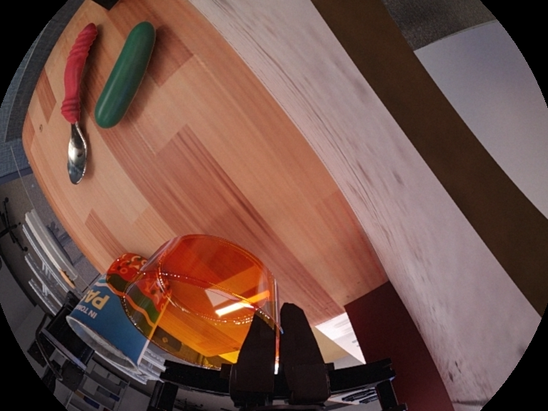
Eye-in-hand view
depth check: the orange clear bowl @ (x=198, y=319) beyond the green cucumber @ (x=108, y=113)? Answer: Yes.
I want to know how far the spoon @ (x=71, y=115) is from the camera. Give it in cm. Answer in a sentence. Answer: The spoon @ (x=71, y=115) sits about 8.1 cm away.
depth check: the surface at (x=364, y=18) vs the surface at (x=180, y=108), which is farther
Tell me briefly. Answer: Farther: the surface at (x=180, y=108)
